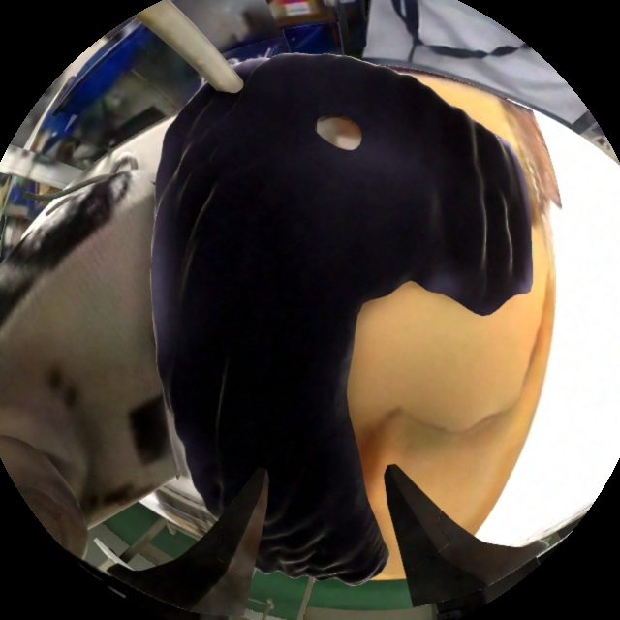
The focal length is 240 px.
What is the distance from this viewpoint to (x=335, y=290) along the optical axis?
114 mm

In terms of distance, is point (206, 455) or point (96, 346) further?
point (206, 455)

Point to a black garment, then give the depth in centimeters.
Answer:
[256, 333], 11.8 centimeters

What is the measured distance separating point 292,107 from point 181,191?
9.8cm

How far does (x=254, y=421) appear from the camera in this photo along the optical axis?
0.121 meters

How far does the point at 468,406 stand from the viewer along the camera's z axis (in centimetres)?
12.7

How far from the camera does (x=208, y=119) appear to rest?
0.369 ft

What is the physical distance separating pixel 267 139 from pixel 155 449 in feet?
0.845

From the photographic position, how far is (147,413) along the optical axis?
149 mm

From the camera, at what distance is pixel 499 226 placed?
109 millimetres

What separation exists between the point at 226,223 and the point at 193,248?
2.4 centimetres

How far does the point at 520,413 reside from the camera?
11.9 centimetres

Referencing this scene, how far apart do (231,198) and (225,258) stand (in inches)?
1.34

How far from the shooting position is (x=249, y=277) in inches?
4.79

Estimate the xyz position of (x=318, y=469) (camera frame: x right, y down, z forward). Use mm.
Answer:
(5, 94, 118)

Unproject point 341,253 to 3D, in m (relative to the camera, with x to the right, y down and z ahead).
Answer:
(0.015, -0.027, 0.110)
